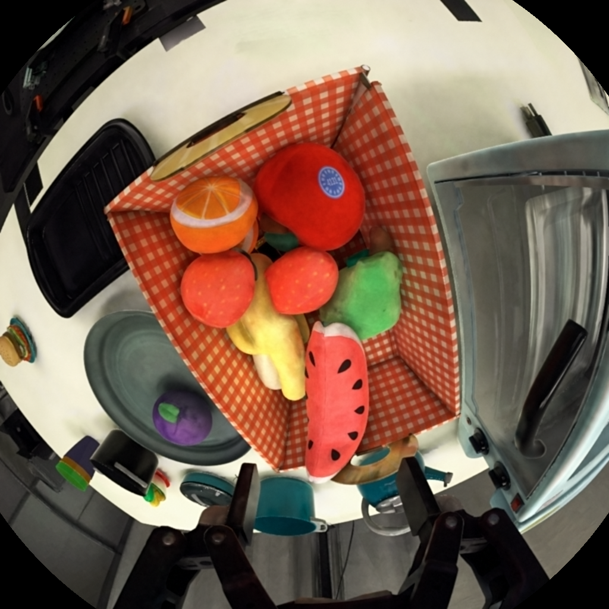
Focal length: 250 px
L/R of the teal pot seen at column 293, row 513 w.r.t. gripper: left
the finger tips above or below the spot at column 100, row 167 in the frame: below
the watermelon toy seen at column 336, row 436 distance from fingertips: 6.5 cm
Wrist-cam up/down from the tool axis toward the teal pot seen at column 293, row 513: down
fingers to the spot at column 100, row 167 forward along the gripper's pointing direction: 12.6 cm
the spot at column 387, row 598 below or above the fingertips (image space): below
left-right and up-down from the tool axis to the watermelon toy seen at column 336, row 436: right 1.2 cm / down 3.2 cm
